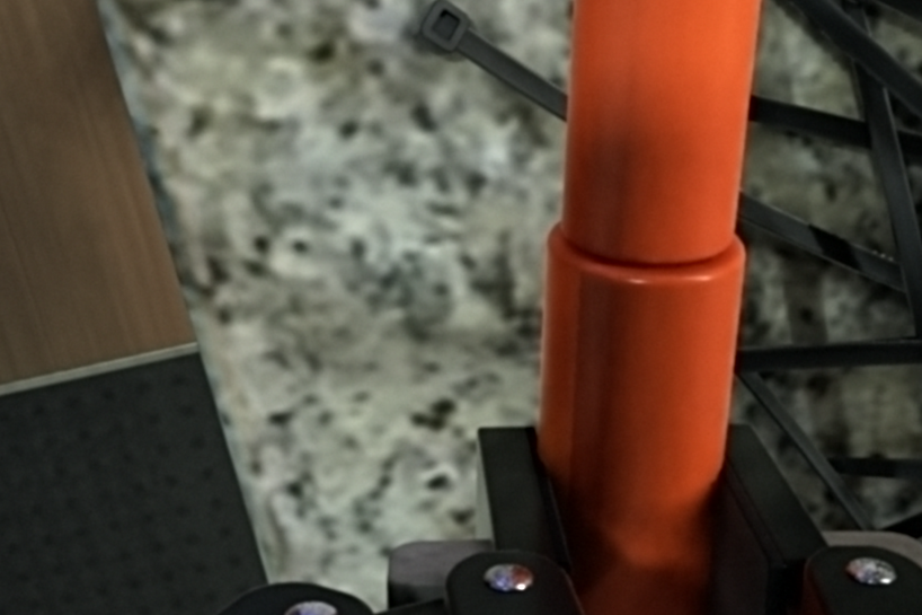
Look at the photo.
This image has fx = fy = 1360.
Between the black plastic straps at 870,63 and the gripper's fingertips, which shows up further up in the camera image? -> The black plastic straps at 870,63.
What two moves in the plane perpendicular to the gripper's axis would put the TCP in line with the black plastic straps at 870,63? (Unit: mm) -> 49 millimeters to the right, 48 millimeters up.
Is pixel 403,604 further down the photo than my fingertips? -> Yes.
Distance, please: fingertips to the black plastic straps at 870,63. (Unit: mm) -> Roughly 90 millimeters.
